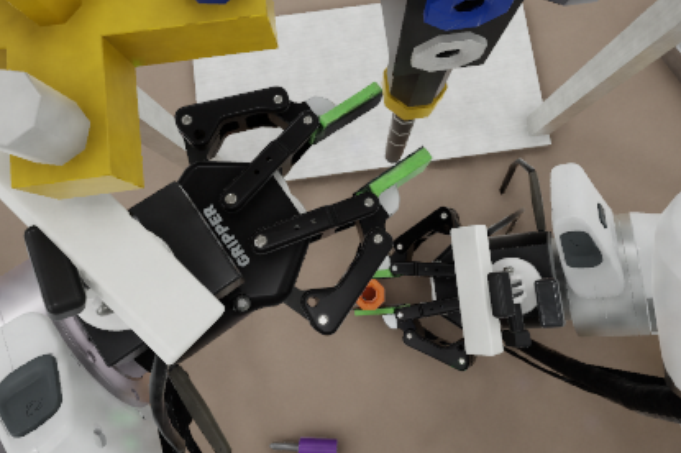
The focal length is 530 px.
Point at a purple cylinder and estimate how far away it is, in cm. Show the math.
Pixel: (314, 452)
Endpoints: (269, 448), (335, 448)
Size in pixels = 335 - 269 = 66 px
Actual size ≈ 5.9 cm
Depth = focal length * actual size / size in pixels = 530 * 5.9 / 66 = 47.4 cm
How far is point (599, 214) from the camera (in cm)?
35.8
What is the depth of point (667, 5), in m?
0.29
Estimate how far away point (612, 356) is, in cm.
49.0
